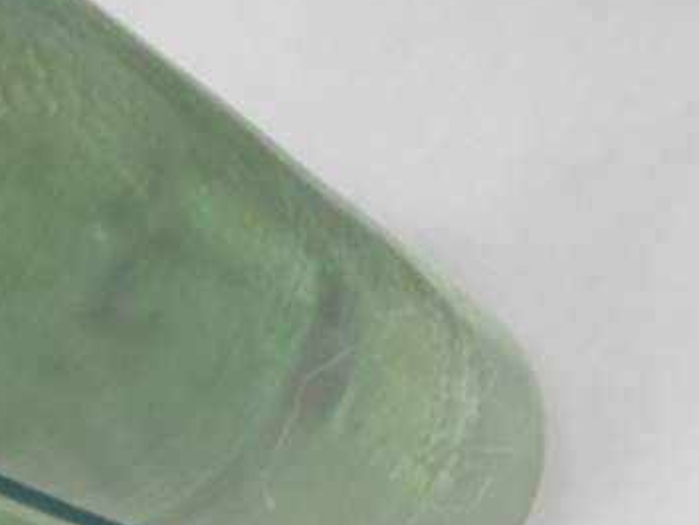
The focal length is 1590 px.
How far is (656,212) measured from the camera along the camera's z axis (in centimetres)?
24.6

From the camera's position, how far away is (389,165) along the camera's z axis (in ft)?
0.911

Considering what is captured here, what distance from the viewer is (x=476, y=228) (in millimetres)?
263

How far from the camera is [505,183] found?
0.263m

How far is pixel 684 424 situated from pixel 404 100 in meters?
0.084

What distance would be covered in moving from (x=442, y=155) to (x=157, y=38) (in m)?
0.078

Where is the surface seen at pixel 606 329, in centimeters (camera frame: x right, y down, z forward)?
(4.0, 1.0, 24.3)

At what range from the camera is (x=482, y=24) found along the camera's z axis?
0.916 feet

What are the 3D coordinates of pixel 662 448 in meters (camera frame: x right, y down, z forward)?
(0.046, 0.027, 0.230)

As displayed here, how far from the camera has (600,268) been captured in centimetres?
24.7

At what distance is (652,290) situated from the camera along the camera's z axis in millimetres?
241

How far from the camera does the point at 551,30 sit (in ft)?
0.888
